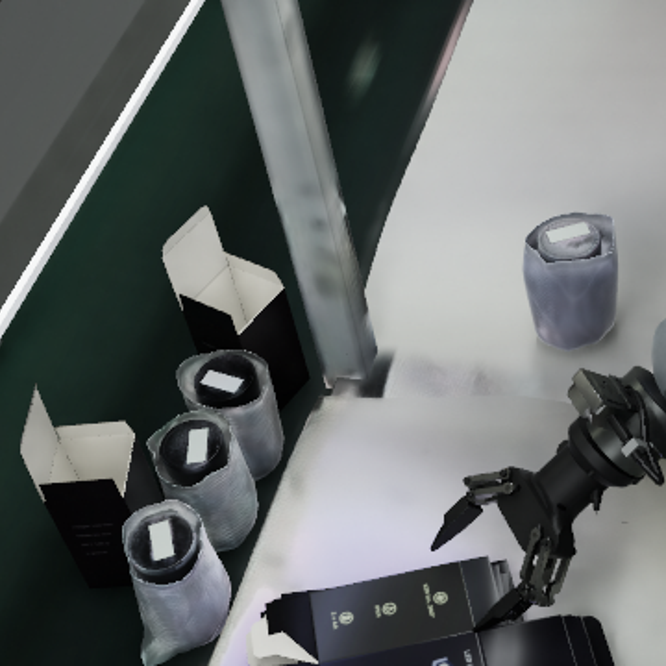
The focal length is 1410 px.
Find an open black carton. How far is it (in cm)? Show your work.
Position in the image: (111, 491)
Edge pixels: (44, 503), (143, 457)
Size in the image = √((143 - 44)² + (503 - 457)²) = 109 px
Physical size ≈ 10.5 cm
Distance from the camera = focal length · physical size / size in the image = 1410 · 10.5 / 109 = 135.8 cm
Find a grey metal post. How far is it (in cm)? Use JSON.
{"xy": [296, 108], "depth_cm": 124.1}
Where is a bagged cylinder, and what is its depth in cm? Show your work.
Position in the image: (578, 300)
Edge pixels: (569, 213), (569, 351)
Size in the image = 351 - 213 = 138 px
Physical size ≈ 14.2 cm
Distance from the camera = focal length · physical size / size in the image = 1410 · 14.2 / 138 = 145.1 cm
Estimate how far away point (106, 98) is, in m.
0.637
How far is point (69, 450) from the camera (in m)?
1.355
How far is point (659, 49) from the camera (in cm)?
179.4
